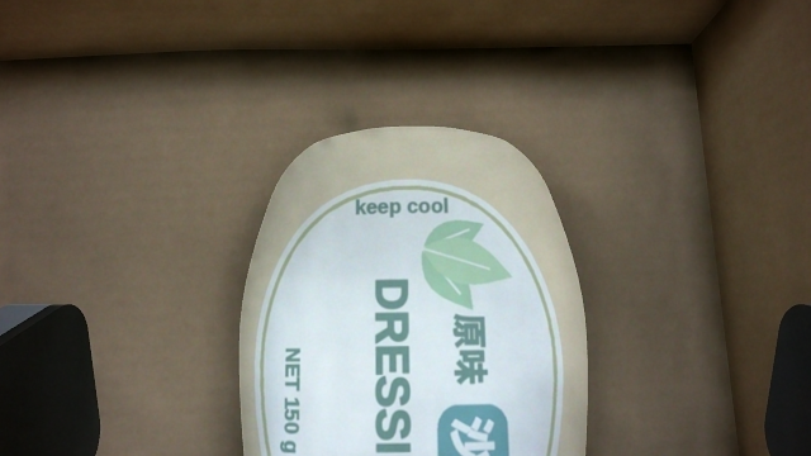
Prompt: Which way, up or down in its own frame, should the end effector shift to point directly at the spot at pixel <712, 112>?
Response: up

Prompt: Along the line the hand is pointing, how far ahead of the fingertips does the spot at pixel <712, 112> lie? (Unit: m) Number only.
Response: 0.082

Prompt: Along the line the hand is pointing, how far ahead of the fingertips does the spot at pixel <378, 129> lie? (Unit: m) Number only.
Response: 0.054

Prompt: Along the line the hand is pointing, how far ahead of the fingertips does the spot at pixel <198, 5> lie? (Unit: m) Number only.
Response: 0.080

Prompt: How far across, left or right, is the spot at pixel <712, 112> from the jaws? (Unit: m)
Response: right by 0.075

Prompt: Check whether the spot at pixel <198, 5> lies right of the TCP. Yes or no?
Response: No.

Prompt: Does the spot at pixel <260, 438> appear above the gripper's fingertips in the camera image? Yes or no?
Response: No.

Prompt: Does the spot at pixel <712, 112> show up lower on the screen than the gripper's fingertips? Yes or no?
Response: No.

